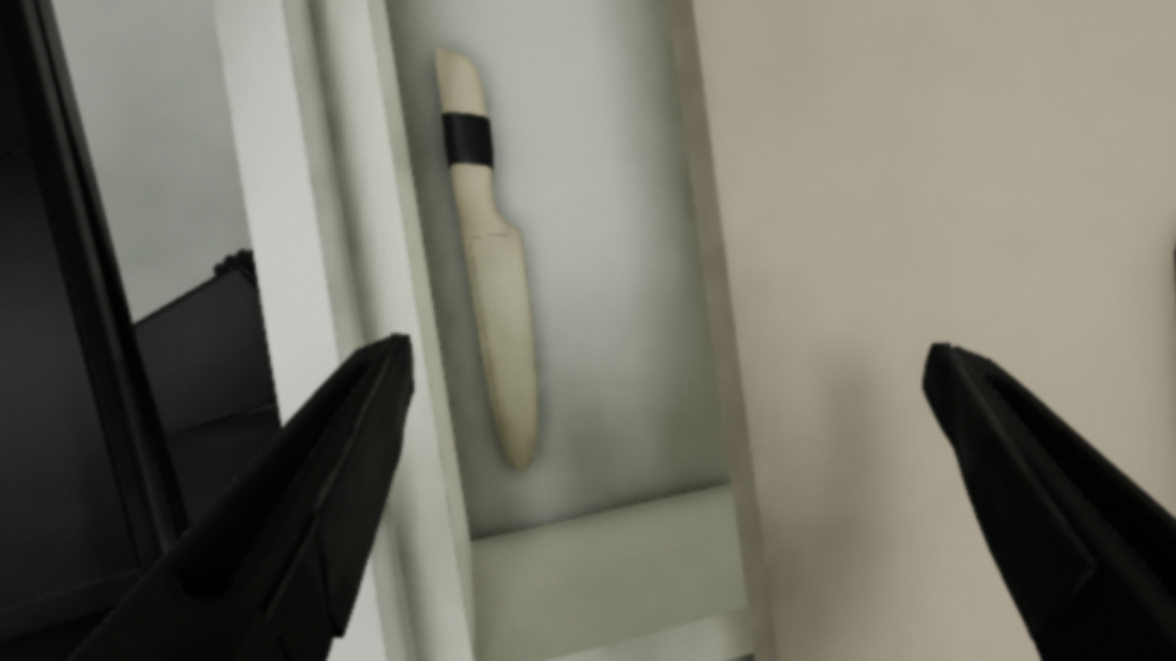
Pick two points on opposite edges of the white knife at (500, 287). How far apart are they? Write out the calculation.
True size ≈ 19.9 cm
Edges: (458, 54), (532, 461)
Apparent size = √((532 - 458)² + (461 - 54)²) = 414 px
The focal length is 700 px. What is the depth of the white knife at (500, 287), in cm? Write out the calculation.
Distance = focal length · true size / apparent size = 700 · 19.9 / 414 = 33.6 cm
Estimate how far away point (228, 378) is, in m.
0.619
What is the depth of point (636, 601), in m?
0.265
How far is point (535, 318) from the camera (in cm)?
35.4
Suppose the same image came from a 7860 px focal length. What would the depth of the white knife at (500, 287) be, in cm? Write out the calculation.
Distance = focal length · true size / apparent size = 7860 · 19.9 / 414 = 377.8 cm
